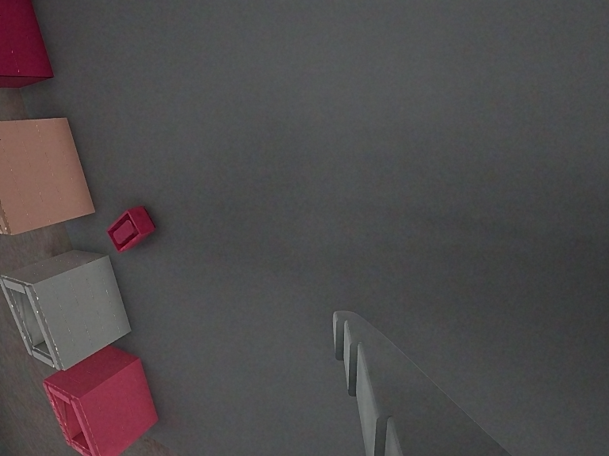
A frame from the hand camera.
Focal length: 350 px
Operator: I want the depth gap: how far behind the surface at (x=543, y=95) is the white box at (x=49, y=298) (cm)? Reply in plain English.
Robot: 12.3 cm.
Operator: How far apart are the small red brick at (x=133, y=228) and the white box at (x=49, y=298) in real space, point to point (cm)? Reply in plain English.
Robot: approx 7.6 cm
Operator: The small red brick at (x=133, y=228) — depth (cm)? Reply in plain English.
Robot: 20.1 cm from the camera.
